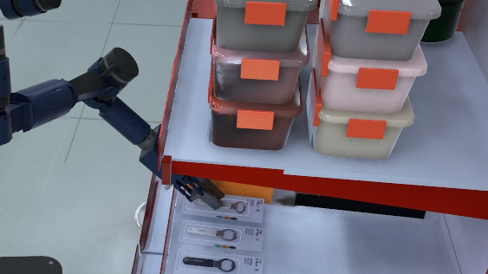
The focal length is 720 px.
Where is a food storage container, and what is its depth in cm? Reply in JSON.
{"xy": [254, 77], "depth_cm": 95.4}
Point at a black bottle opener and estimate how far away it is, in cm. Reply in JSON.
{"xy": [212, 264], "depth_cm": 131.0}
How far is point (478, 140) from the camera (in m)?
1.071
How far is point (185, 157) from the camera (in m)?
1.032
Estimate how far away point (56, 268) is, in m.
2.113
